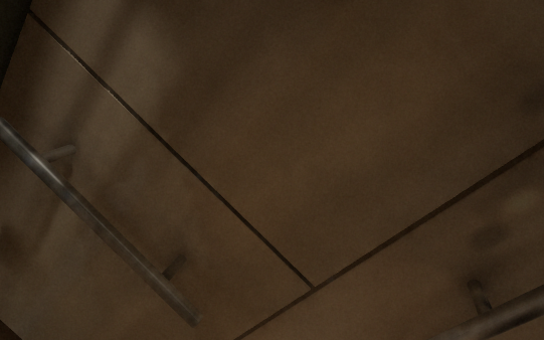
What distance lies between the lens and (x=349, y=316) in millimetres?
237

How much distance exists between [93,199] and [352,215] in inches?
8.30

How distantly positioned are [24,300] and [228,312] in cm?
25.2

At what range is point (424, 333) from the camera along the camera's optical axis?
0.224 m

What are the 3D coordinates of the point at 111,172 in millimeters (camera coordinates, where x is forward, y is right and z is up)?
(254, -127, -2)

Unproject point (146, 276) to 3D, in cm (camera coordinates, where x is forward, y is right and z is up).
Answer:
(22.0, -8.6, -7.3)

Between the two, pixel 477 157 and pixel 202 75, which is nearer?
pixel 477 157

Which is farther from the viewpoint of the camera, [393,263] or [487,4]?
[393,263]

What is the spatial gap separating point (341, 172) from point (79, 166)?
0.680 feet

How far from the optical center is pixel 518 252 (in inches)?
7.38

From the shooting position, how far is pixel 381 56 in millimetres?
172

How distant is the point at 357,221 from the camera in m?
0.209

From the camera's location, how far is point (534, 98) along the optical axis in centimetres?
16.0

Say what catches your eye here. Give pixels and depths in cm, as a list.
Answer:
- drawer [110,297]: 31.0 cm

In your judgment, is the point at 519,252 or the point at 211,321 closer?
the point at 519,252

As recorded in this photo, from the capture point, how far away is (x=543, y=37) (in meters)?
0.151

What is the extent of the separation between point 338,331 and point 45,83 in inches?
11.35

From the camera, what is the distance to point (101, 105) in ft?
0.768
